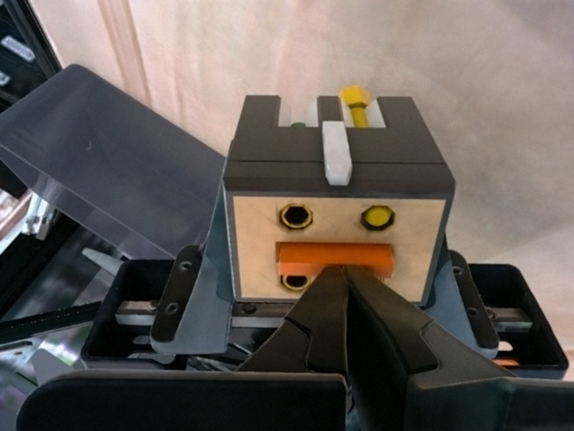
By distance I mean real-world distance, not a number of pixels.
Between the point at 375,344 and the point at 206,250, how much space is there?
0.279ft

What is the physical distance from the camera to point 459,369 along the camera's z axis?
0.200 feet

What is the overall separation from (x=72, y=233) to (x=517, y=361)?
47.3 centimetres

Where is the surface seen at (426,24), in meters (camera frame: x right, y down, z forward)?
(0.047, -0.064, 0.150)

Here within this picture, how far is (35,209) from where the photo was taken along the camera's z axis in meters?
0.473

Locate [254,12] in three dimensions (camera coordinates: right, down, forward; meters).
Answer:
(-0.014, -0.086, 0.189)

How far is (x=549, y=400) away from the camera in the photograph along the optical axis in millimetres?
36

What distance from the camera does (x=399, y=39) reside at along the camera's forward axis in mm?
161

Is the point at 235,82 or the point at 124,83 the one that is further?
the point at 124,83

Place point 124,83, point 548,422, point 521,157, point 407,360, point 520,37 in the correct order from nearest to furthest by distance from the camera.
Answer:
point 548,422 < point 407,360 < point 520,37 < point 521,157 < point 124,83

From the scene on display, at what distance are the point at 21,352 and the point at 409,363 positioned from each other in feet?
1.673

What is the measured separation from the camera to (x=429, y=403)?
5.2 centimetres

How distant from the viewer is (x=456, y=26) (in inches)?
5.71

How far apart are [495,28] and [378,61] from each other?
46 millimetres

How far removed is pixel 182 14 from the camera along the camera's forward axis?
217 millimetres

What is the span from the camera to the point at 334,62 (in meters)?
0.188

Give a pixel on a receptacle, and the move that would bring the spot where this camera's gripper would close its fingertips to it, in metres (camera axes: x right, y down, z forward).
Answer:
[299, 219], offset (-0.010, -0.018, 0.001)

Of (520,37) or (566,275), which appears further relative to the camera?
(566,275)
